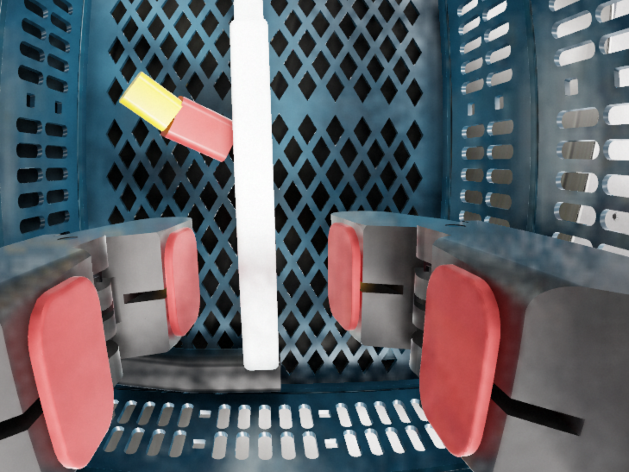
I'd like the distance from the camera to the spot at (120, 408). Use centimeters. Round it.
17
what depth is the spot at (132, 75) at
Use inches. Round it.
7
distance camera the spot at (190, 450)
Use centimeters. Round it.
15
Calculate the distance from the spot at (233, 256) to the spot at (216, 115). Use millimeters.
68
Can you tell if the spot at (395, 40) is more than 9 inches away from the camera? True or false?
False.
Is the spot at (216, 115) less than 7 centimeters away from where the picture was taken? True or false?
False.
